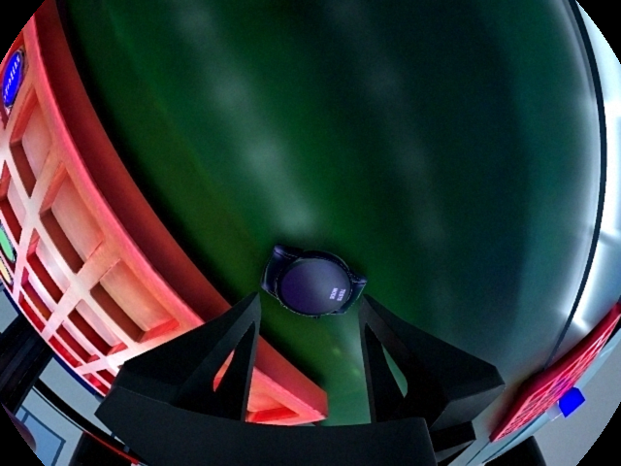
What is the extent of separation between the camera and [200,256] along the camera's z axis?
13.1 centimetres

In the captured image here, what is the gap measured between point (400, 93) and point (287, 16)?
0.063 metres

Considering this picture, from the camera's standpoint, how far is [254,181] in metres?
0.113

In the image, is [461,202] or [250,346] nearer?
[250,346]

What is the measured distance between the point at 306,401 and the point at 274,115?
0.181 meters

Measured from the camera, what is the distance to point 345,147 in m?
0.106

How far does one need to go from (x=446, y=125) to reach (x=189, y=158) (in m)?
0.129

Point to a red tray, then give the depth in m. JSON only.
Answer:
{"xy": [541, 381], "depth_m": 0.214}

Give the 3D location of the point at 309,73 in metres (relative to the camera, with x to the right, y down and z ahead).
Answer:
(-0.001, -0.070, 0.092)

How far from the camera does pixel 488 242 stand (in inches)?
5.01

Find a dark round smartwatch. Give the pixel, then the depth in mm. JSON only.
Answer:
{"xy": [325, 284], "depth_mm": 125}

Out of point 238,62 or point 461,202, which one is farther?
point 461,202

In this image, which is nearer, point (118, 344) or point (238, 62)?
point (238, 62)

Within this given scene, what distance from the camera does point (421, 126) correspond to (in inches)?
3.96

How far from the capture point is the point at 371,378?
0.287ft

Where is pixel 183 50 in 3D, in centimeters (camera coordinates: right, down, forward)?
(-6.1, -8.8, 8.3)

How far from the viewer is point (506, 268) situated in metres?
0.137

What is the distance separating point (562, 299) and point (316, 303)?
281mm

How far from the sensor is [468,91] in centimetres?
9.1
